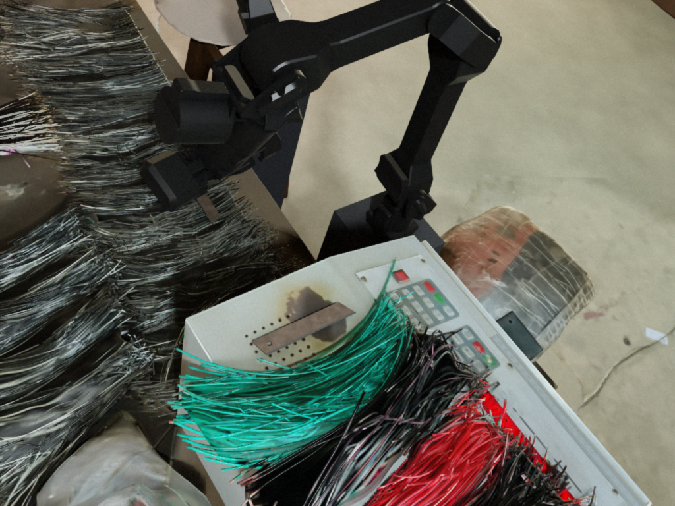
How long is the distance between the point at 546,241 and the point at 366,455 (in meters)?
0.898

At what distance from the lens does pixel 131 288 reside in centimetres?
81.0

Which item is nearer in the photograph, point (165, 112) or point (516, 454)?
point (516, 454)

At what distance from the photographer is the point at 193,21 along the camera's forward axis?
1.456m

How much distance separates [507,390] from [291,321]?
0.234 meters

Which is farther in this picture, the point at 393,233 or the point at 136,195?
the point at 393,233

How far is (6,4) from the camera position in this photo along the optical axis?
44.94 inches

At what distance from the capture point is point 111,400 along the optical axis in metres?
0.747

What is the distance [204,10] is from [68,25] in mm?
416

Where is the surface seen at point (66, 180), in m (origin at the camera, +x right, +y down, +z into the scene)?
(-0.405, -0.108, 0.926)

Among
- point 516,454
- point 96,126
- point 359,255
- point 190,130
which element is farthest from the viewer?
point 96,126

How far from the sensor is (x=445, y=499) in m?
0.519

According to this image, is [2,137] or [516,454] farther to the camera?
[2,137]

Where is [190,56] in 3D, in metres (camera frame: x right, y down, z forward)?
(-0.367, -0.493, 1.549)

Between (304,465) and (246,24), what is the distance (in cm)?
82.0

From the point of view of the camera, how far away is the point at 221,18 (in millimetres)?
1473

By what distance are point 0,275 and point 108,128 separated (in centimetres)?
31.3

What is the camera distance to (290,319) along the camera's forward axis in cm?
59.8

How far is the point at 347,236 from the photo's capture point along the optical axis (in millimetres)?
1035

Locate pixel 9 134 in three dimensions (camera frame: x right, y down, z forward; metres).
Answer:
(-0.478, -0.173, 0.901)

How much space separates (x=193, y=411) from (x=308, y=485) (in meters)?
0.112

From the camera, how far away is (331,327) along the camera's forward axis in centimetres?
60.4

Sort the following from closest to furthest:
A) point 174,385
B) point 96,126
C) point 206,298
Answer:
point 174,385 → point 206,298 → point 96,126
